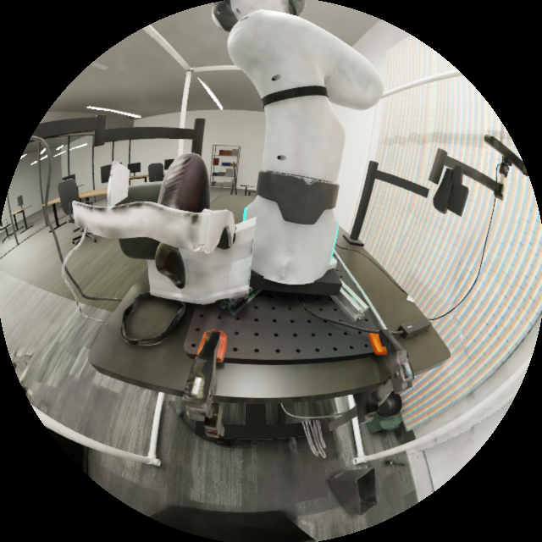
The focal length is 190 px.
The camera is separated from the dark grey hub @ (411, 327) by 260 mm.
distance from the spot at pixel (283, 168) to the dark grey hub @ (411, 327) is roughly 326 mm
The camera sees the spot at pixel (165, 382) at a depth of 163 mm.
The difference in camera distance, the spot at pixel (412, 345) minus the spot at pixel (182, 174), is 123 mm.
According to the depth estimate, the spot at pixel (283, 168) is 202 mm from the camera.
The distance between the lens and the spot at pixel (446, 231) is 623 mm.
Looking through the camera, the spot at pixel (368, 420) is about 189 mm away.
